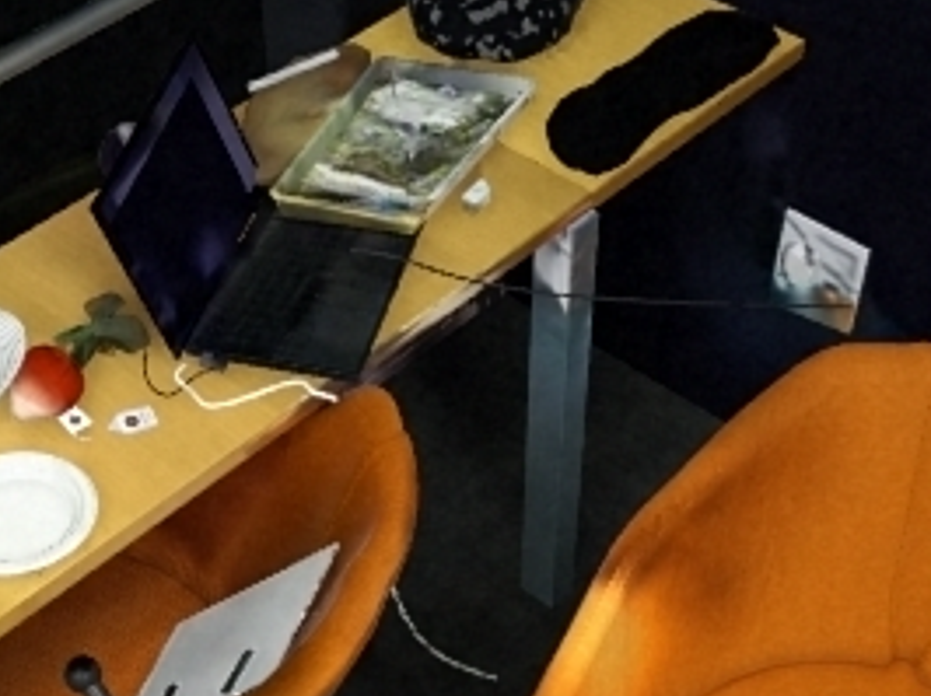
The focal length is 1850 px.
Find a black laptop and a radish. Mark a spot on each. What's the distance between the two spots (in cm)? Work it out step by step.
Black laptop: pixel (246, 306), depth ≈ 212.5 cm
Radish: pixel (47, 382), depth ≈ 198.7 cm
Difference in the image plane ≈ 22.8 cm
Depth difference = 212.5 − 198.7 = 13.8 cm
Straight-line distance = √(difference in the image plane² + depth difference²) = √(22.8² + 13.8²) = 26.7 cm
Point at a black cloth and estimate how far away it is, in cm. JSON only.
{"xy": [726, 43], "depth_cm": 244.8}
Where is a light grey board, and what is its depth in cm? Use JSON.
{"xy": [222, 638], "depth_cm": 203.7}
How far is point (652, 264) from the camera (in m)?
2.954
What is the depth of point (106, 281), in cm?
218.6
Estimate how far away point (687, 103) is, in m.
2.358
